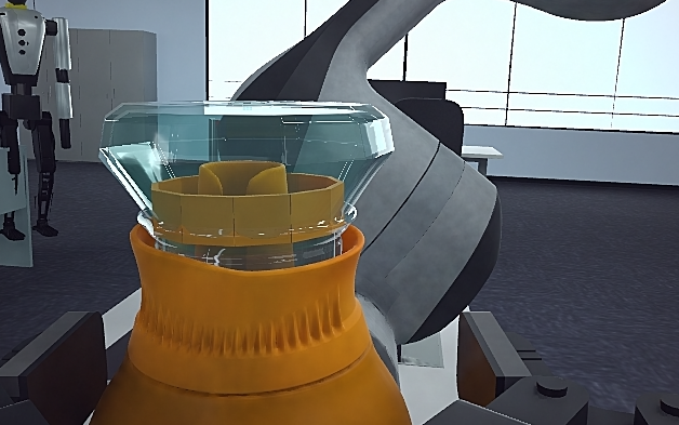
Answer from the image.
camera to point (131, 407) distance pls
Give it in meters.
0.131 meters
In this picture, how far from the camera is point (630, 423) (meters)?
0.107 meters
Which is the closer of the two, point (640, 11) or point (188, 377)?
Point (188, 377)
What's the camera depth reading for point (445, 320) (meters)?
0.379 meters
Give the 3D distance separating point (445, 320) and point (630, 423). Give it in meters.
0.274 meters
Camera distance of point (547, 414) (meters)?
0.100 meters
